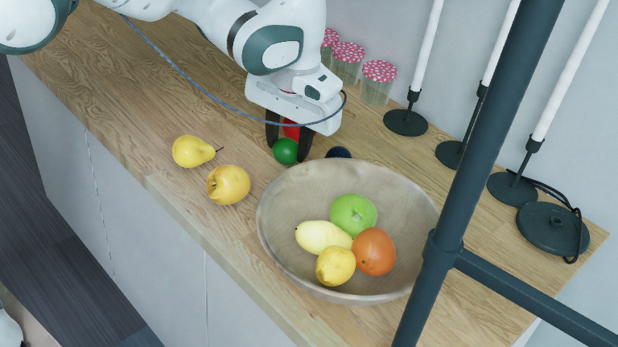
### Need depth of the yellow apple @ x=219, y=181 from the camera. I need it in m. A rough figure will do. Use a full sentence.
The yellow apple @ x=219, y=181 appears at a camera distance of 1.00 meters.

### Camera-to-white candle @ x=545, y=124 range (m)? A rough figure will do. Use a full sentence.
The white candle @ x=545, y=124 lies at roughly 1.05 meters from the camera.

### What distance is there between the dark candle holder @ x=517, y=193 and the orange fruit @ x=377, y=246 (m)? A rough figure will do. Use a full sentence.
A straight line from the dark candle holder @ x=517, y=193 to the orange fruit @ x=377, y=246 would be 0.44 meters long.

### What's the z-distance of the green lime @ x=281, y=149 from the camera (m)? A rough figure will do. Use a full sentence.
Looking through the camera, the green lime @ x=281, y=149 is about 1.08 meters away.

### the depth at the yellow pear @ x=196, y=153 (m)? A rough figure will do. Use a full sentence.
From the look of it, the yellow pear @ x=196, y=153 is 1.09 meters from the camera.

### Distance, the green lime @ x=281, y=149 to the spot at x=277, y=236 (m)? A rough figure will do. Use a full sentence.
The distance of the green lime @ x=281, y=149 from the spot at x=277, y=236 is about 0.22 meters.

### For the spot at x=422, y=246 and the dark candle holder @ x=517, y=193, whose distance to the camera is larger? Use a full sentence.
Between the spot at x=422, y=246 and the dark candle holder @ x=517, y=193, the more distant from the lens is the dark candle holder @ x=517, y=193.

